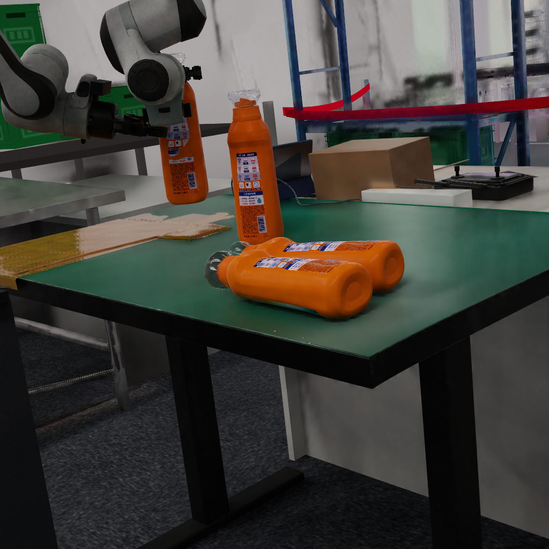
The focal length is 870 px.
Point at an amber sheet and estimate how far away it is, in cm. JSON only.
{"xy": [101, 238], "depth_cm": 198.3}
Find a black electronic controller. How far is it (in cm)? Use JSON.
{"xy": [505, 190], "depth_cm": 198.1}
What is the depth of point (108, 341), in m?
3.01
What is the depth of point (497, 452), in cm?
206.8
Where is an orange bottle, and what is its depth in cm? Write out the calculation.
Position in the image: (286, 288)
Edges: (291, 308), (298, 257)
Size in pixels = sqrt((298 - 291)^2 + (308 - 257)^2) = 51 px
Actual size ≈ 7.6 cm
Depth = focal length * actual size / size in pixels = 870 * 7.6 / 51 = 129.6 cm
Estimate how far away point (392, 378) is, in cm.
225.3
